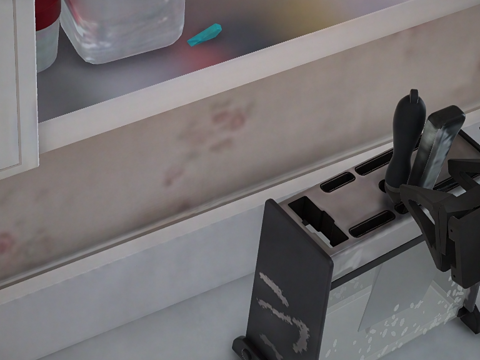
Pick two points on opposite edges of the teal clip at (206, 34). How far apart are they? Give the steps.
Real size ≈ 2.3 cm
Edge pixels: (190, 45), (220, 26)
Apparent size = √((220 − 190)² + (45 − 26)²) = 36 px
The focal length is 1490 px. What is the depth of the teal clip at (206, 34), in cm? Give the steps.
Distance from the camera = focal length × real size ÷ apparent size = 1490 × 2.3 ÷ 36 = 95.2 cm
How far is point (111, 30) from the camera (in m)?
0.86
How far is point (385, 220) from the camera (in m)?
1.26
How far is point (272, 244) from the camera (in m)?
1.27
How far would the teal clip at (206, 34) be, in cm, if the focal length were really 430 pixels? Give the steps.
Distance from the camera = focal length × real size ÷ apparent size = 430 × 2.3 ÷ 36 = 27.5 cm
